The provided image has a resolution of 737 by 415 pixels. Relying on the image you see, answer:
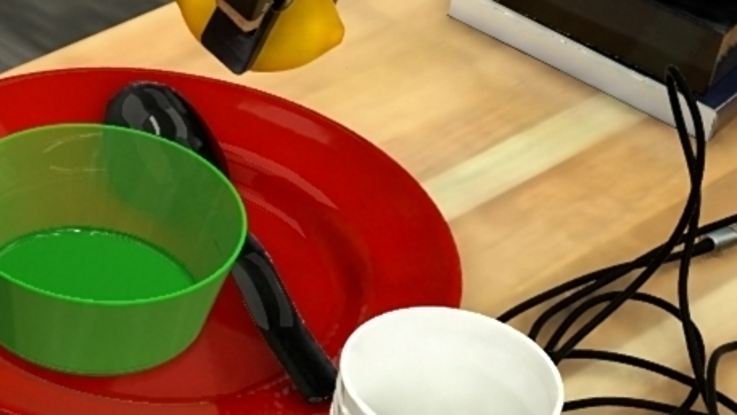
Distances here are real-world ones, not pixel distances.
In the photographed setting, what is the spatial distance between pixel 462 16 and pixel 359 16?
0.165 ft

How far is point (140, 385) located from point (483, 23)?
1.101 ft

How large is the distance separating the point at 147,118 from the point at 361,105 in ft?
0.412

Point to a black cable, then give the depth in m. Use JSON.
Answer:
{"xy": [716, 230], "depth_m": 1.299}

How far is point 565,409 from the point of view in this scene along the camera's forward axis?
1183mm

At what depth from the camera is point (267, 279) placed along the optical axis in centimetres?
118.6

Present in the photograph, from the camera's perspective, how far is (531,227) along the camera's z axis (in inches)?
50.90

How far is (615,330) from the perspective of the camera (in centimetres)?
124.0

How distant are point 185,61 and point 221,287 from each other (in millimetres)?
178

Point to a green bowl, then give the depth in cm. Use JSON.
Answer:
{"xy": [63, 288], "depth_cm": 119.7}

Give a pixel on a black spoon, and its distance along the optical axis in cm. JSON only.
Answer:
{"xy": [311, 361], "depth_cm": 115.1}

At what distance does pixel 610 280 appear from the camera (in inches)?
49.25

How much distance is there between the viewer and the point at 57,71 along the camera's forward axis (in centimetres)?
129.3

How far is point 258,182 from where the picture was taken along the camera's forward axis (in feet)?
4.183

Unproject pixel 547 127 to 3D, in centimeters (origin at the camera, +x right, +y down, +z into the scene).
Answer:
(8.3, -3.7, 136.0)

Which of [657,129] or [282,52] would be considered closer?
[282,52]

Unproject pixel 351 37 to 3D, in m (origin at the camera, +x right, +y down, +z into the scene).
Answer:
(-0.008, -0.081, 1.399)

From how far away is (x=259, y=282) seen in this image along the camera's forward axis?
1.184m

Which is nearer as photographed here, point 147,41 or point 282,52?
point 282,52
